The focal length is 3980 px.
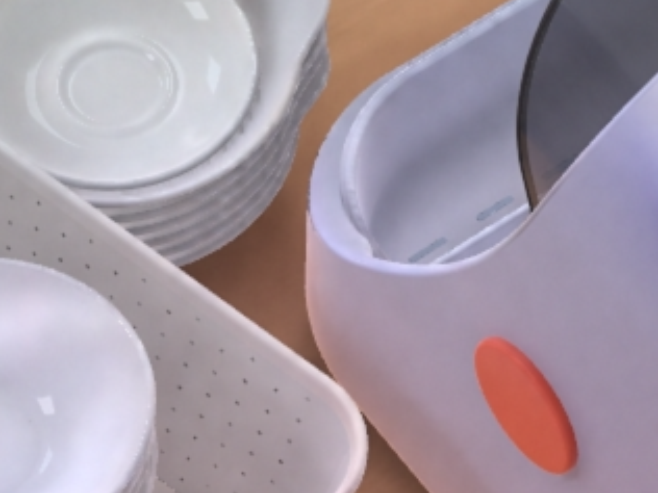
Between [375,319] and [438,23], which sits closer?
[375,319]

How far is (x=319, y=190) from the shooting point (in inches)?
45.17

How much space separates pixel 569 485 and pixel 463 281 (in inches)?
2.46

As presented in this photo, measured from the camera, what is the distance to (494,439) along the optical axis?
1088 millimetres

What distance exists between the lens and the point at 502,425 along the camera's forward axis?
106.8 cm

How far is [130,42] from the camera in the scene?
1.192 metres

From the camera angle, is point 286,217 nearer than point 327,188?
No

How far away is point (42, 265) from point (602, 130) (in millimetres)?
248

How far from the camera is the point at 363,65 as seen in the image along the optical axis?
1.263 metres

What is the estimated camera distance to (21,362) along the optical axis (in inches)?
43.22

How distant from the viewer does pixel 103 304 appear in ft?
3.564

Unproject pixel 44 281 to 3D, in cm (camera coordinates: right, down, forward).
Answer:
(-7.8, 1.0, 109.1)

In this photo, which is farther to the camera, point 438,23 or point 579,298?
point 438,23

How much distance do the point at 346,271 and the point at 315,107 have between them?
147 millimetres

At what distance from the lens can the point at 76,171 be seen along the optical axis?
3.810 feet

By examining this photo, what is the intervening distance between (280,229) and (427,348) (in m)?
0.147

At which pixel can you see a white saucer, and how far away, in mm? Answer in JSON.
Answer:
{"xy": [130, 86], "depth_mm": 1185}

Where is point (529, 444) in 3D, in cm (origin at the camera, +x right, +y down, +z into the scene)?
(5.3, 5.3, 105.9)
